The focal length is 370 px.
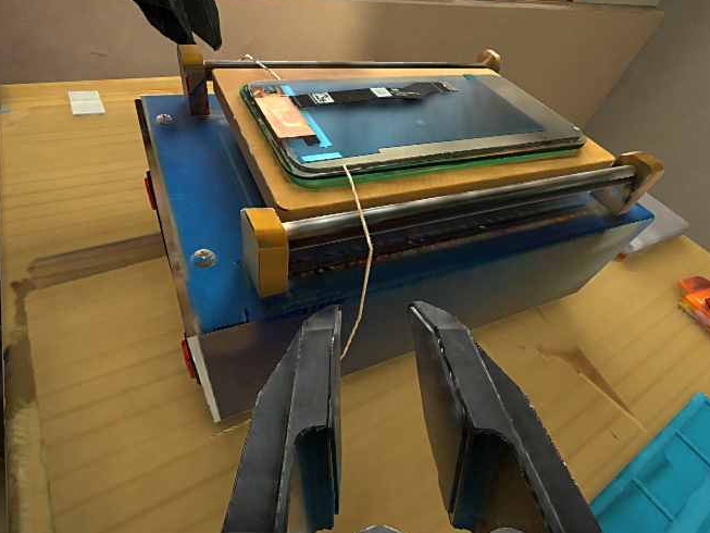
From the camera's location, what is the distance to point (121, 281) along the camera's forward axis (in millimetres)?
215

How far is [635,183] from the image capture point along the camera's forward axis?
204 mm

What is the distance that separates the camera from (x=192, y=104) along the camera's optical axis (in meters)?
0.189

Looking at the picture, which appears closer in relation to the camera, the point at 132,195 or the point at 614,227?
the point at 614,227

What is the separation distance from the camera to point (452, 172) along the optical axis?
0.163m

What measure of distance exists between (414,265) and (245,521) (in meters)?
0.118

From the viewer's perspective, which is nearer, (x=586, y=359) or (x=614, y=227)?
(x=614, y=227)

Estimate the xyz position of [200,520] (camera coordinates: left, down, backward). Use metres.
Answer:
(0.066, 0.108, -0.151)

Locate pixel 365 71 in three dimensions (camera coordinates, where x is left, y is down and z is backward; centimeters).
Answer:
(-0.6, -11.5, -21.7)

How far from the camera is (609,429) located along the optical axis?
0.226 m

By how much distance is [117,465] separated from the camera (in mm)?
156

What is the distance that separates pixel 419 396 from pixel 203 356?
0.132 metres

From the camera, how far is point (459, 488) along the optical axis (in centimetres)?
6.4

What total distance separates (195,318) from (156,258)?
0.140 meters

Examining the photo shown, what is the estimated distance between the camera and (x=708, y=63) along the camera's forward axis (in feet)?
3.296

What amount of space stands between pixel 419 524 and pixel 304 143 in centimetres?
17.7

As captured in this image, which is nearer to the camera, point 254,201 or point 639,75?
point 254,201
